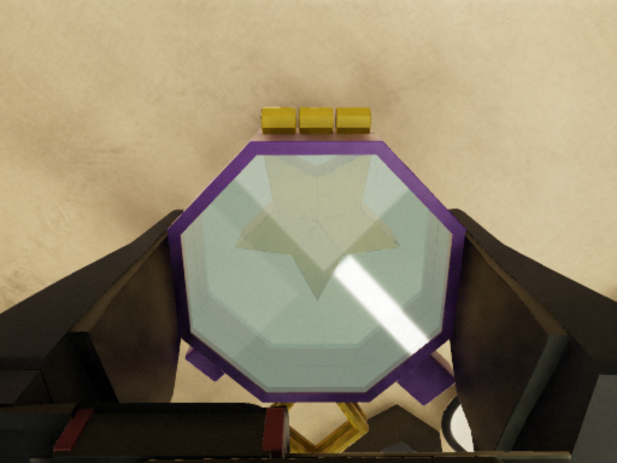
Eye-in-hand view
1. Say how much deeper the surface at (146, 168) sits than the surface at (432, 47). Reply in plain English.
My estimate is 1.5 inches.
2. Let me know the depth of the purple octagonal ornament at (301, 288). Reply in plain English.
Approximately 5.0 inches.
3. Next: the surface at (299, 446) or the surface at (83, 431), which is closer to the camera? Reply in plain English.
Should be the surface at (83, 431).
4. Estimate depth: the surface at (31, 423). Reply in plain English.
2.6 inches or so.
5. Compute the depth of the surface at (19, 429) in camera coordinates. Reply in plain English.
Maybe 2.7 inches.
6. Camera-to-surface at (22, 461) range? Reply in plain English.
Somewhere near 2.8 inches.
